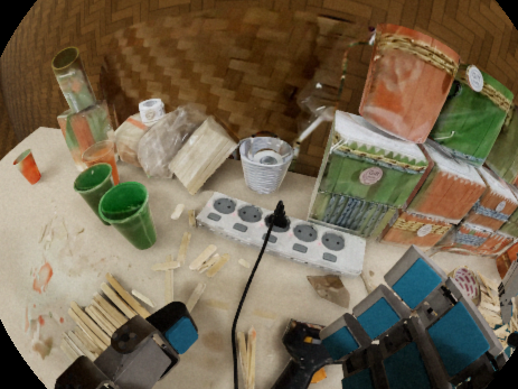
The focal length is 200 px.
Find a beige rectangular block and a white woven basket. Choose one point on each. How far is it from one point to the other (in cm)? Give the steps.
Beige rectangular block: at (200, 160), depth ≈ 33.9 cm
White woven basket: at (265, 182), depth ≈ 33.4 cm
Offset across the image ≈ 11.8 cm
Depth offset = 33.9 - 33.4 = 0.5 cm
Total distance = √(offset across the image² + depth offset²) = √(11.8² + 0.5²) = 11.8 cm
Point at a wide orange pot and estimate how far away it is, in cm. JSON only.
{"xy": [398, 94], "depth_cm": 15.9}
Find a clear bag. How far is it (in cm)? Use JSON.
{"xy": [167, 140], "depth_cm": 33.3}
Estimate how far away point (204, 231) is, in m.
0.291
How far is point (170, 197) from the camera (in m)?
0.331
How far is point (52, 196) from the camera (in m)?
0.279
